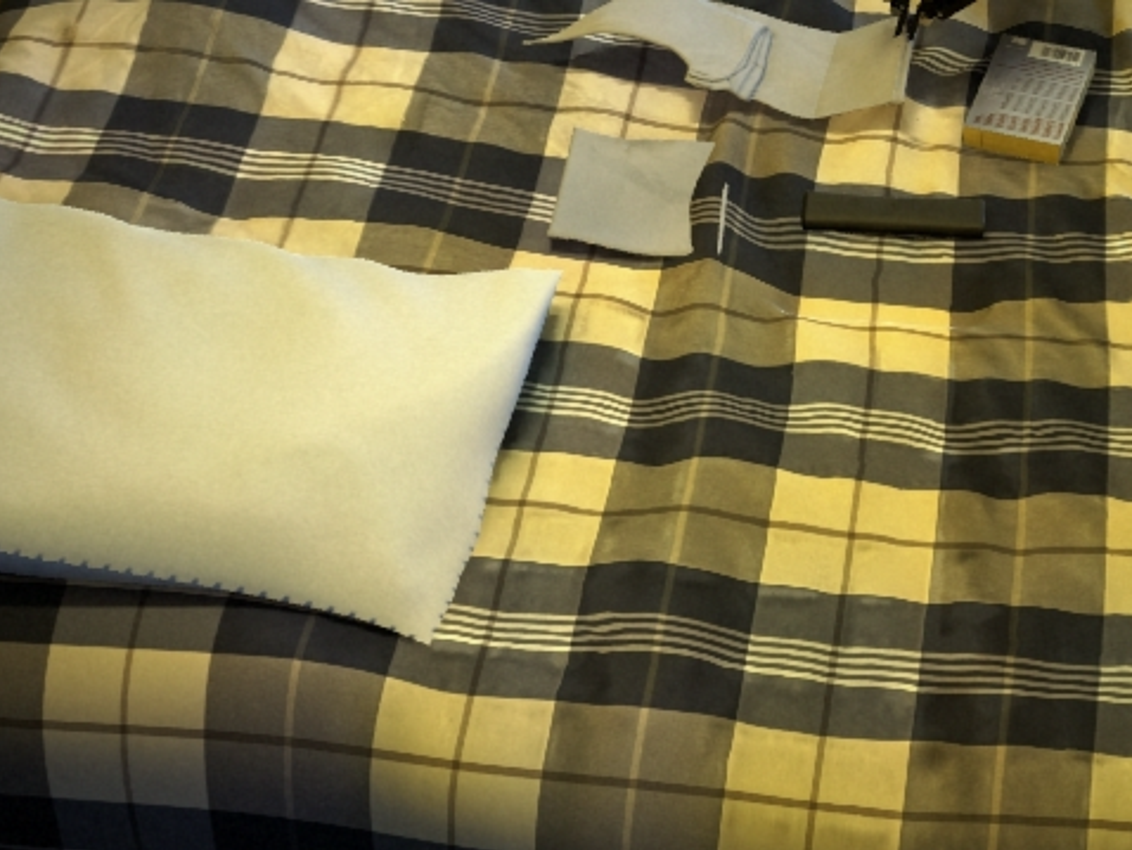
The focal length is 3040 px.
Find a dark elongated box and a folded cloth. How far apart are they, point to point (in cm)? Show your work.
Dark elongated box: pixel (934, 211), depth: about 309.1 cm
Folded cloth: pixel (635, 183), depth: about 315.2 cm
Difference across the image: about 30.7 cm
Depth difference = 315.2 - 309.1 = 6.1 cm
Total distance = sqrt(difference across the image^2 + depth difference^2) = sqrt(30.7^2 + 6.1^2) = 31.3 cm
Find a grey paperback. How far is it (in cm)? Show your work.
Position in the image: (1026, 126)
Edge pixels: (982, 80), (1077, 116)
Size in the image = sqrt((1077 - 982)^2 + (116 - 80)^2) = 102 px
True size: about 11.0 cm
Depth = focal length * true size / size in the image = 3040 * 11.0 / 102 = 327.8 cm
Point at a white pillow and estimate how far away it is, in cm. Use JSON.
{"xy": [72, 389], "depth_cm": 277.6}
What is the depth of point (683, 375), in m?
2.91
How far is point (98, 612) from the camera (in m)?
2.68
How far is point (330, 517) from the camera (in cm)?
268.1
